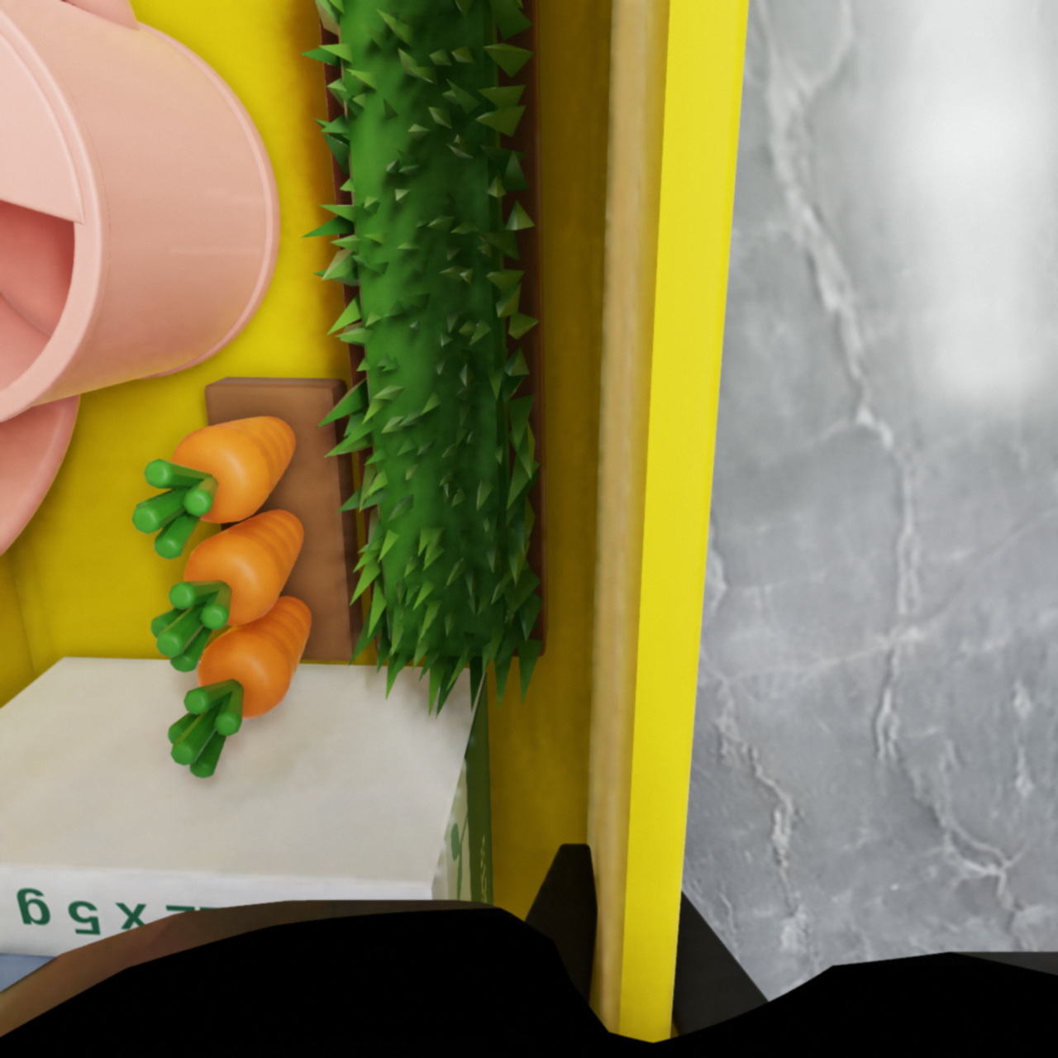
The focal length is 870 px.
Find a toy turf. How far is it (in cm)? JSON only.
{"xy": [464, 283], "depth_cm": 11.9}
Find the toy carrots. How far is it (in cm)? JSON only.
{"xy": [278, 500], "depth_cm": 14.7}
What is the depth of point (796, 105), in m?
0.148
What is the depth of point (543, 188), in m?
0.136
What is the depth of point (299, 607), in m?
0.150
